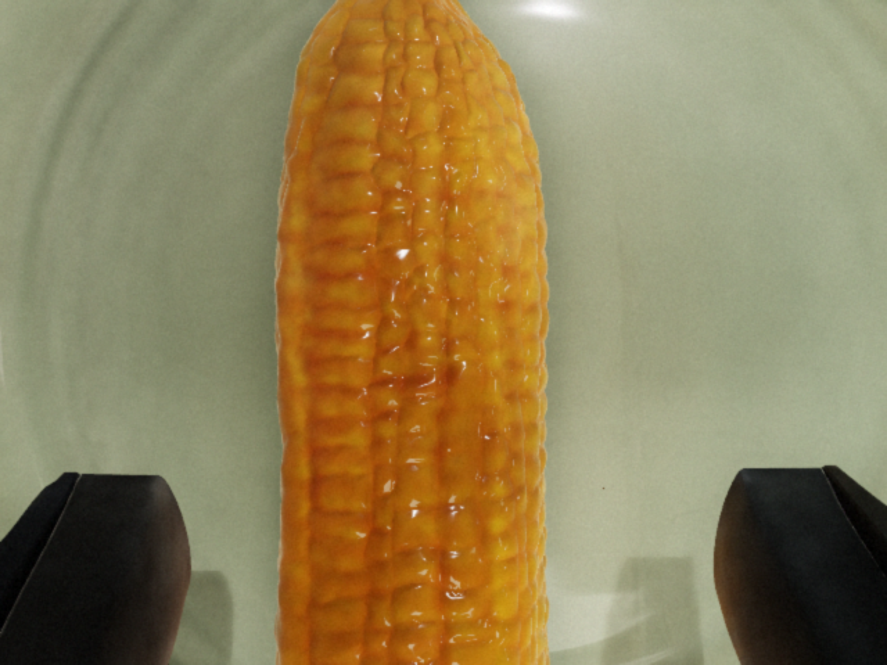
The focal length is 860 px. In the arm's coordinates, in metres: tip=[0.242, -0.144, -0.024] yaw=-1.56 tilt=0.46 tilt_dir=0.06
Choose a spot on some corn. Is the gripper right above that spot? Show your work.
Corn: pixel (408, 348)
Where the gripper would land: (454, 523)
Gap right in the picture ≈ -0.006 m
Gap up in the picture ≈ 0.023 m
Picture right, in the arm's axes = (cos(yaw), sin(yaw)) = (cos(-1.56), sin(-1.56)) = (0.011, -1.000)
Picture up, in the arm's axes = (-sin(yaw), cos(yaw)) = (1.000, 0.011)
Move = gap right * picture right + gap up * picture up = -0.006 * (0.011, -1.000) + 0.023 * (1.000, 0.011) = (0.023, 0.006) m
New position = tip + move = (0.242, -0.144) + (0.023, 0.006) = (0.265, -0.138) m
Length of the move = sqrt(0.023^2 + 0.006^2) = 0.024 m
Lined up (within 0.02 m)? 0.024 >= 0.02, so no
